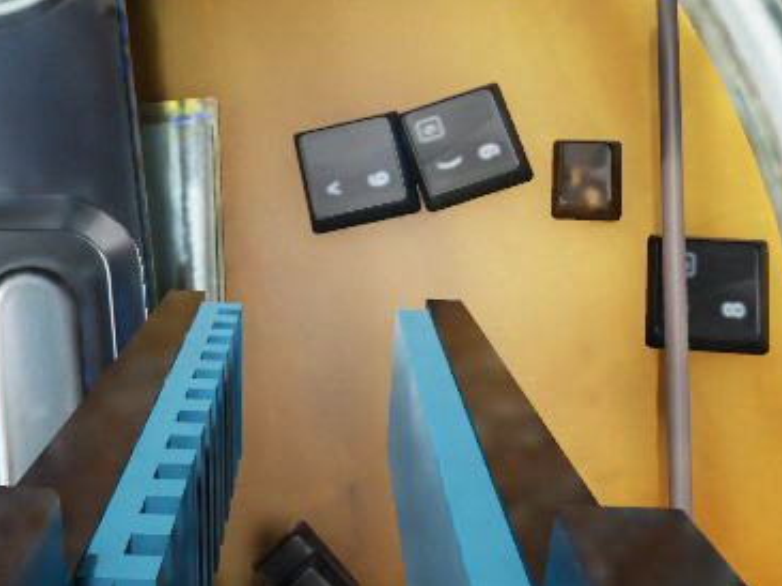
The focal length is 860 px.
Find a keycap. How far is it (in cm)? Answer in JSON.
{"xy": [447, 170], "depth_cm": 13.7}
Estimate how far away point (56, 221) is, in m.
0.110
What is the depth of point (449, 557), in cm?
4.8
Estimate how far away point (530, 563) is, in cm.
4.3
